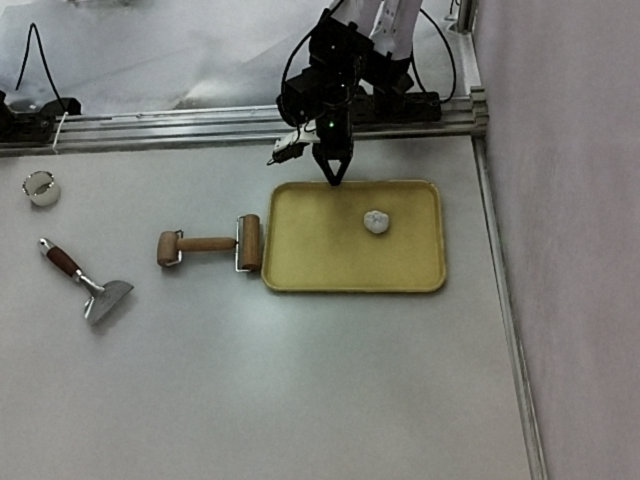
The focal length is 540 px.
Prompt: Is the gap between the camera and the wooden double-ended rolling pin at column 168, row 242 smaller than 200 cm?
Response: yes

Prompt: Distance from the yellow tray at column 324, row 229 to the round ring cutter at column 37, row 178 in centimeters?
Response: around 57.7 cm

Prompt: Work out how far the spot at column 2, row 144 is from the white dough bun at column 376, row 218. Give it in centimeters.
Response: around 80.8 cm

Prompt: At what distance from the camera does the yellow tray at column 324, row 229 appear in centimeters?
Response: around 96.0 cm

